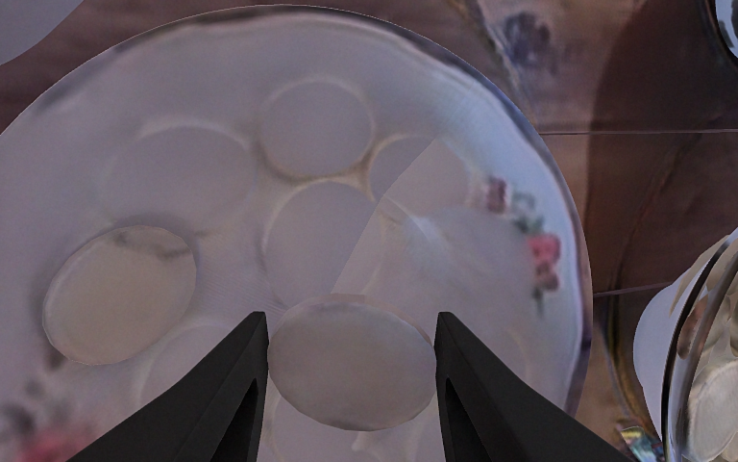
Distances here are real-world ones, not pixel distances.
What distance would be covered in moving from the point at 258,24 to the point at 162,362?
4.72 inches

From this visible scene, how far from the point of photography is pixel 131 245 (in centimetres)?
14.7

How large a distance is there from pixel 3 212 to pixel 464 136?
145mm

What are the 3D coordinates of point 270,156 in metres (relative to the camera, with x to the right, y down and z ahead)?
(-0.036, -0.027, 0.171)

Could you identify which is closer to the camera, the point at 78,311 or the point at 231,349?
the point at 231,349

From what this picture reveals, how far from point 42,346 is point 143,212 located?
0.157 ft

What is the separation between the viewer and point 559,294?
0.633 feet

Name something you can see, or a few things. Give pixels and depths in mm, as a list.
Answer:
- slice (314,366): 111 mm

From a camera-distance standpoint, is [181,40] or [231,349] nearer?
[231,349]

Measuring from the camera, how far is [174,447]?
0.059 metres

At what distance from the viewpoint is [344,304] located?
4.06 inches

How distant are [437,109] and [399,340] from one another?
3.72 inches

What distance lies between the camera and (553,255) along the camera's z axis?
0.191 m

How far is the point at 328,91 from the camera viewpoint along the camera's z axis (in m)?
0.159

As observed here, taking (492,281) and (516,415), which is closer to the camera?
(516,415)

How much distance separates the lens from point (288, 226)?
18.2 cm

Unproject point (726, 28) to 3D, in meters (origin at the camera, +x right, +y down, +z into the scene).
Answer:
(0.192, -0.108, 0.252)

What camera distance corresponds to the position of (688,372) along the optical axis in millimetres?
170
